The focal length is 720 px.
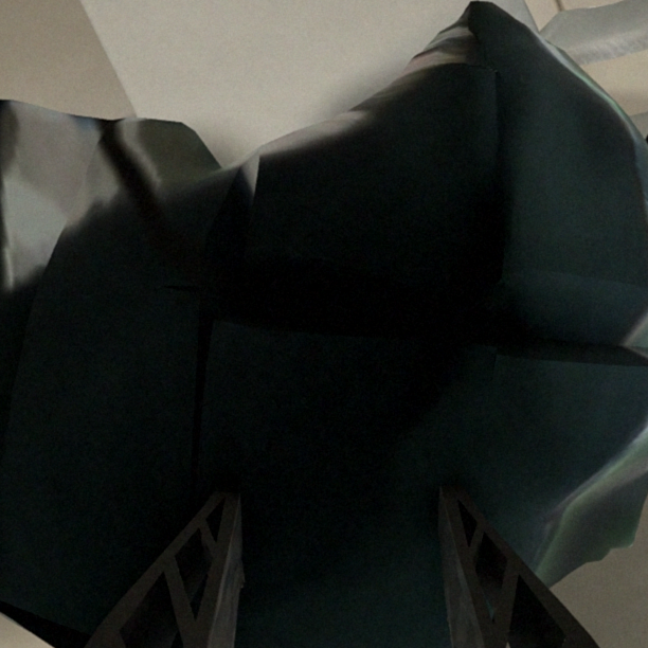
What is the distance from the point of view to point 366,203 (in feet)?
0.39

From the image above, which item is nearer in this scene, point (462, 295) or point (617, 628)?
point (462, 295)

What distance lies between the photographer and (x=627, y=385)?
11.7cm

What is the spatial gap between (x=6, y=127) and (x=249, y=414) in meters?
0.10

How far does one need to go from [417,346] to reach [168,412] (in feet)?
0.14

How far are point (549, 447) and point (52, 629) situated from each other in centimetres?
10.2

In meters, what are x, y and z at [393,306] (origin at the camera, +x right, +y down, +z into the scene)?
(0.012, -0.003, 0.126)

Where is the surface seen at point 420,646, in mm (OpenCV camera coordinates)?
(18, 60, 135)

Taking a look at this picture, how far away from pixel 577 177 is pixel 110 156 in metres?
0.09

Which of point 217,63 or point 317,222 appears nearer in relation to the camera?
point 317,222

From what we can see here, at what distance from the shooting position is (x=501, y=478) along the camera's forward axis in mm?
121

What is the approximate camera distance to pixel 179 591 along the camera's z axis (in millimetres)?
102

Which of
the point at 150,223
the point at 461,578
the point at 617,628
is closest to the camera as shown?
the point at 461,578

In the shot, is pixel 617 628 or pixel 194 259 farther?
pixel 617 628

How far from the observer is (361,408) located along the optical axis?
0.12 meters

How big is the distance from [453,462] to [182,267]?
56 mm

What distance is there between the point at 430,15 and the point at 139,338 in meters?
0.64

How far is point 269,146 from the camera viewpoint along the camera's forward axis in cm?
13.3

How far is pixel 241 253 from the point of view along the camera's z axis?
5.42 inches

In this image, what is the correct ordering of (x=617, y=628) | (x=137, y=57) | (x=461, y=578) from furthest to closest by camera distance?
(x=137, y=57) > (x=617, y=628) > (x=461, y=578)

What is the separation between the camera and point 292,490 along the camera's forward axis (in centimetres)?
12.0

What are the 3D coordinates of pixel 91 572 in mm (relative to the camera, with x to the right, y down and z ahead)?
(-41, 44, 128)

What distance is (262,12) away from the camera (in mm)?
672
